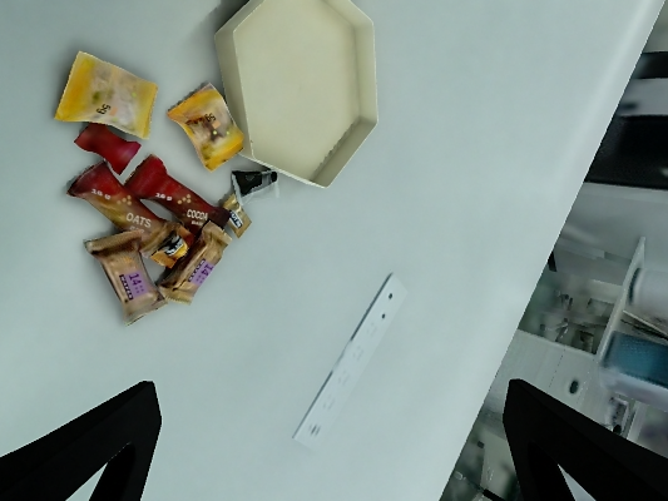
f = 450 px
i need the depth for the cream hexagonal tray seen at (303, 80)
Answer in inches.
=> 19.9 inches
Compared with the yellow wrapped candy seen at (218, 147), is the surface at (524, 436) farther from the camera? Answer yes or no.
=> no
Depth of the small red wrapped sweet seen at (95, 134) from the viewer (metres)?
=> 0.360 metres
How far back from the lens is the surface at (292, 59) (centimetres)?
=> 48.8 centimetres
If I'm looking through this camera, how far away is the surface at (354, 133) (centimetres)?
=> 57.4 centimetres
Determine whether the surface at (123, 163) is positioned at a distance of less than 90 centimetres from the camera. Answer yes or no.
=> yes
